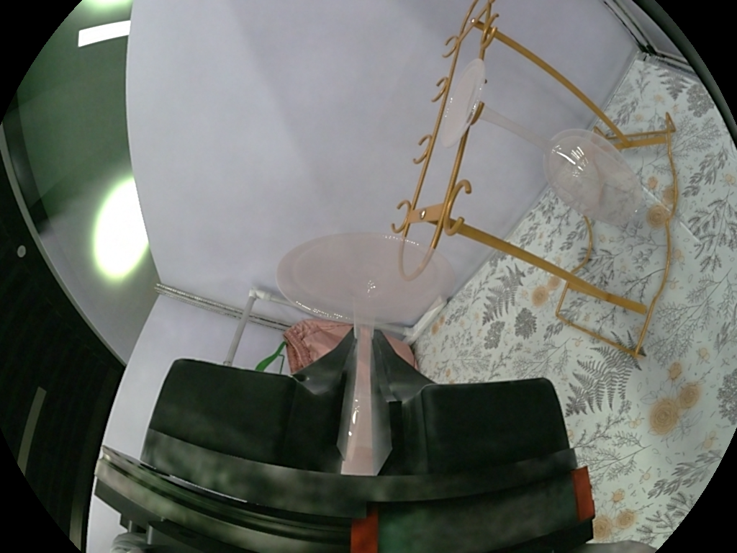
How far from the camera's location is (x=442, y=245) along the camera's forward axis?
0.648 metres

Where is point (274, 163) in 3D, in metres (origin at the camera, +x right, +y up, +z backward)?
(-0.191, 0.230, -0.503)

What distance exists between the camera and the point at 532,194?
52.0 cm

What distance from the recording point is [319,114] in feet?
1.410

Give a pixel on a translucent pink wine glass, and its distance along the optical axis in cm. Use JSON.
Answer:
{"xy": [599, 191], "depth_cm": 14.5}

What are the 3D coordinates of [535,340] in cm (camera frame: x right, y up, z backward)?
(30.0, -11.5, -42.3)

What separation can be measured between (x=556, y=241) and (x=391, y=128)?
371mm

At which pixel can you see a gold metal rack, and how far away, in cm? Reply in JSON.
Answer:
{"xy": [440, 219], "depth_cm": 17.0}

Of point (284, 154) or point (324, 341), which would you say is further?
point (324, 341)

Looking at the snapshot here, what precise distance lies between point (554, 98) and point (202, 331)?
115.2cm

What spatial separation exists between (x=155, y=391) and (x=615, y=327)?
1.109m

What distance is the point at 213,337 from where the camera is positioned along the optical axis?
0.815m

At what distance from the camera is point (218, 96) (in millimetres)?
388

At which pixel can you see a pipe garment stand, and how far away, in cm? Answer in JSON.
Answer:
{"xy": [252, 294], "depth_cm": 74.6}

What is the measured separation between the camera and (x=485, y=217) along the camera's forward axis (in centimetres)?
57.9

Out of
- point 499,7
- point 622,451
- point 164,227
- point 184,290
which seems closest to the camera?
point 622,451

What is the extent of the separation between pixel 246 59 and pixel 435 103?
13.65 inches

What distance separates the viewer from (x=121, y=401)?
54.4 cm

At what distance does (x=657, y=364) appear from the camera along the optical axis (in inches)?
7.50

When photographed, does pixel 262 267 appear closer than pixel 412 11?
No
